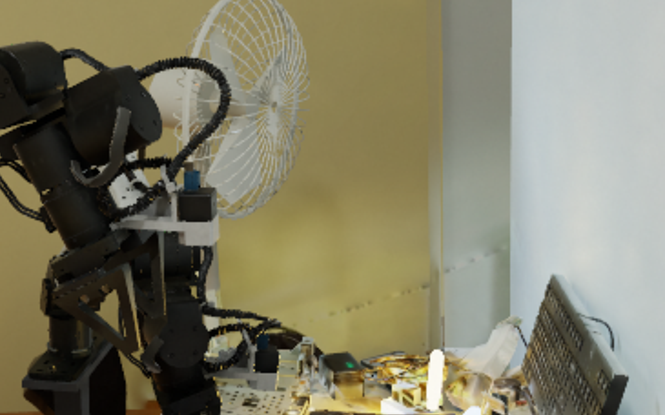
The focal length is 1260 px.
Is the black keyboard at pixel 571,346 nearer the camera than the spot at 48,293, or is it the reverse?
the black keyboard at pixel 571,346
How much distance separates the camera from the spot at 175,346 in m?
around 1.31 metres
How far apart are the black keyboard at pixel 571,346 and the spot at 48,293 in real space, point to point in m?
around 0.75 metres
